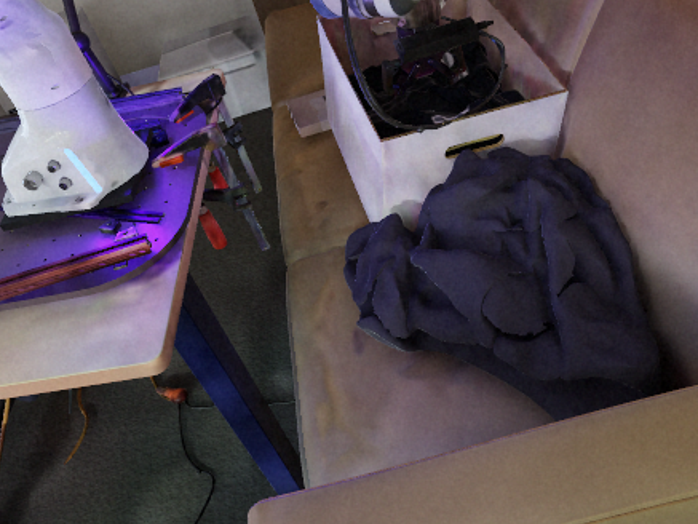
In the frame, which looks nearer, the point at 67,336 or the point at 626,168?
the point at 67,336

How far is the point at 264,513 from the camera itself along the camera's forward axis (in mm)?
611

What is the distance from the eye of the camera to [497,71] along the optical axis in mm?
1221

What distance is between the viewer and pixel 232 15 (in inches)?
106.53

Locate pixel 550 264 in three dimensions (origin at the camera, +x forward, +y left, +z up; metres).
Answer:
(0.860, -0.269, -0.003)

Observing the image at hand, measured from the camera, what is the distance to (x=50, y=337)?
2.457ft

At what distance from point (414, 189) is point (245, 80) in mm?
1578

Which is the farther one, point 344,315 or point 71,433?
point 71,433

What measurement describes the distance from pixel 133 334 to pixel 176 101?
0.48m

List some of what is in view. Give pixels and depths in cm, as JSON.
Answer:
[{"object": "dark jacket", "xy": [526, 264], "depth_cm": 90.3}]

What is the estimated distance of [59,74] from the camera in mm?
780

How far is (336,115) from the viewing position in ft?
4.14

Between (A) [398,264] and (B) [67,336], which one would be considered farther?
(A) [398,264]

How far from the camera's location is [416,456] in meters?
0.89

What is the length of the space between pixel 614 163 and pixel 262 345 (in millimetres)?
1046

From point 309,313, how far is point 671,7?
0.70 m

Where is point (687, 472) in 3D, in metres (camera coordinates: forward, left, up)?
(0.544, -0.281, -0.174)

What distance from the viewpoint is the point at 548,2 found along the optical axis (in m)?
1.07
